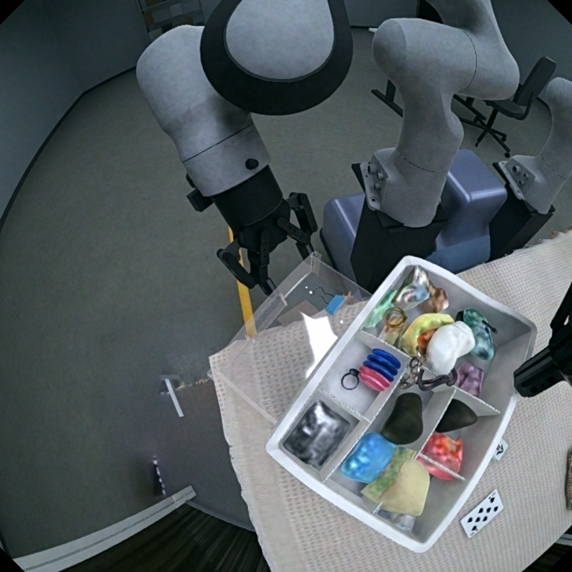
Can you tell how far the black rounded triangle seen at x=465, y=415 is from the camera? I need it in meters. Answer: 0.152 m
depth of the pale yellow wedge seen at x=400, y=501
I need it in meters. Answer: 0.128 m
Is the spot at pixel x=404, y=472 further away from the camera than the shiny grey packet seen at x=324, y=435? Answer: No
